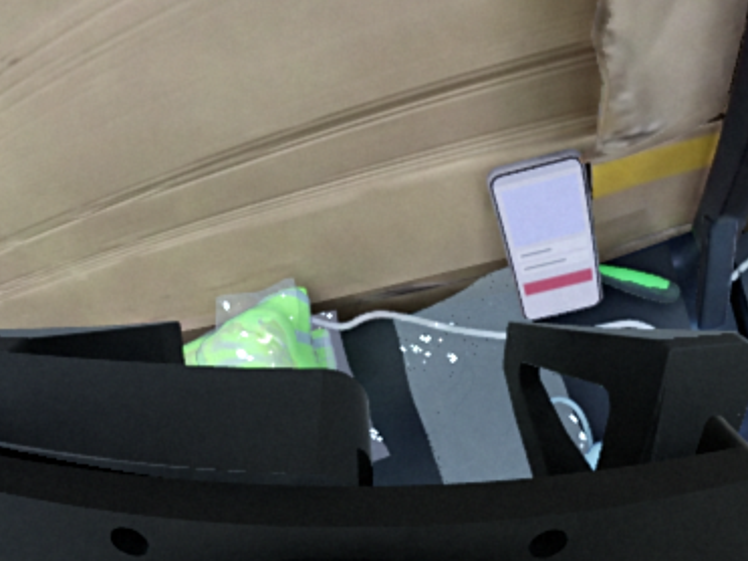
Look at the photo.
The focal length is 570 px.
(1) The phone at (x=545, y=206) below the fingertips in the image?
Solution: no
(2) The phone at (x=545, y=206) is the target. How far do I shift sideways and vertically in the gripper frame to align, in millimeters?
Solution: right: 153 mm, then down: 20 mm
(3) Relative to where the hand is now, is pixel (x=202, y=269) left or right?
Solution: left
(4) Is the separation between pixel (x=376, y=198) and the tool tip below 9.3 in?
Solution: no
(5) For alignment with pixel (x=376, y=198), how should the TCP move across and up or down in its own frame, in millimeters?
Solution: right: 24 mm, then down: 22 mm
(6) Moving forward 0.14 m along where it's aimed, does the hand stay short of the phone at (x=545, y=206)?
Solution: yes
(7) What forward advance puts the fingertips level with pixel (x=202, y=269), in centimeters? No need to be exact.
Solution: approx. 37 cm
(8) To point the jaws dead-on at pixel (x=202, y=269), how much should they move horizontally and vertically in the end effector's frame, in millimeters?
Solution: left: 139 mm, then down: 105 mm
